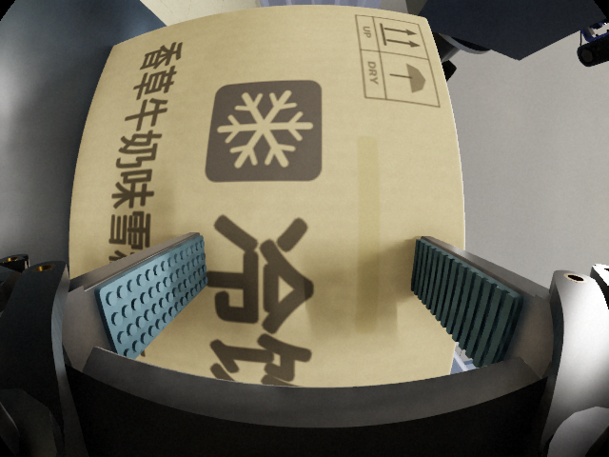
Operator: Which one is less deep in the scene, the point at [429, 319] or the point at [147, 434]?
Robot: Pretty sure it's the point at [147, 434].
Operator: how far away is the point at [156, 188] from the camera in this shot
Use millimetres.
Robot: The point at [156, 188] sits about 105 mm away.
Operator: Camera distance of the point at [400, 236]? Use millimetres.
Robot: It's roughly 100 mm from the lens.
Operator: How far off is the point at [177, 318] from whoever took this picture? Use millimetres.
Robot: It's 101 mm away.
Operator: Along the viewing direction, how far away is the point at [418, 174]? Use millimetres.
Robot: Somewhere near 101 mm.
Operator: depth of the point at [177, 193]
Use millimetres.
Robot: The depth is 104 mm.
